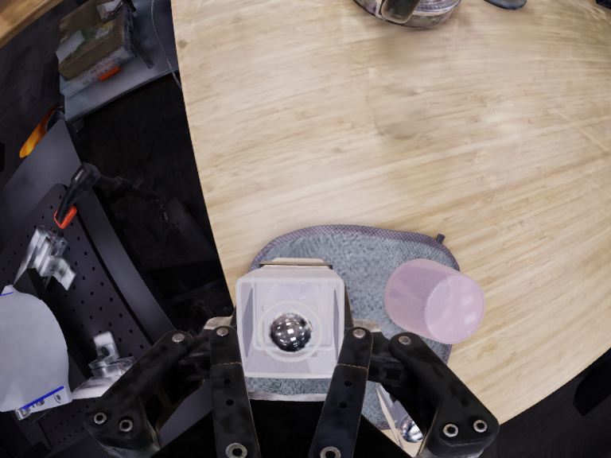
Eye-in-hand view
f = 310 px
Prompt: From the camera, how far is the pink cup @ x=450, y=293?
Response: ~8.4 in.

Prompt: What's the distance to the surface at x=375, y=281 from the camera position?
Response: ~11.6 in.

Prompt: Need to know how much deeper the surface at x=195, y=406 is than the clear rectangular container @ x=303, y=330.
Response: ~9.6 in.

